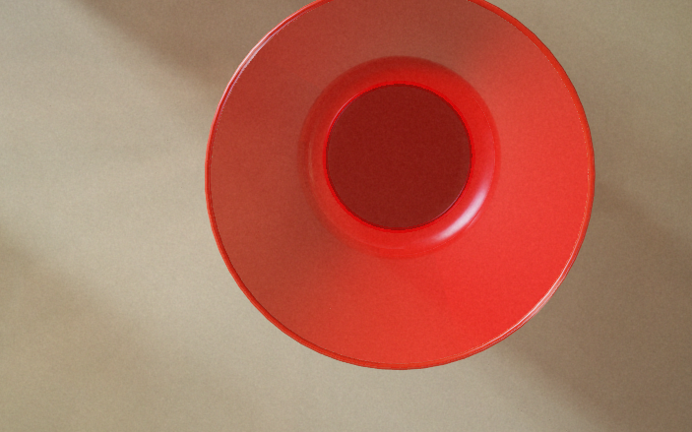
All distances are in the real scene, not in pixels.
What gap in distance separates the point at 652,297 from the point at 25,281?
186 mm

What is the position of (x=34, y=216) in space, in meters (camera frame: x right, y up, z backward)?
(-0.094, 0.000, -0.279)

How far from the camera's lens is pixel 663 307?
0.270 metres

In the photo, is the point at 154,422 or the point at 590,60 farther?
the point at 154,422

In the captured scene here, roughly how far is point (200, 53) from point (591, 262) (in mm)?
127

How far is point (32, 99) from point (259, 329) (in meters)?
0.096

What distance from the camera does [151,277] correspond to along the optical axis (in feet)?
0.914

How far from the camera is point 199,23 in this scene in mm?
269

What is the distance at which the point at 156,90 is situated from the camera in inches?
10.70

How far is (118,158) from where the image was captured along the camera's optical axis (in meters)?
0.275

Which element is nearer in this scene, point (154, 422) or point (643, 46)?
point (643, 46)

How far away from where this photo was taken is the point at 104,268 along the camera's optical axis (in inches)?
10.99

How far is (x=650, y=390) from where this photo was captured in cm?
27.3

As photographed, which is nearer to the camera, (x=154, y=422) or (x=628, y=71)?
(x=628, y=71)

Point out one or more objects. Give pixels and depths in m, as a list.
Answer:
- red plastic cup (439, 222): 0.270 m

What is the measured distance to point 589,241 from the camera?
269mm

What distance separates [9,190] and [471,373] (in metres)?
0.149

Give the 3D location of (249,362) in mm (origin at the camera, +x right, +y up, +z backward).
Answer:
(-29, -44, -280)
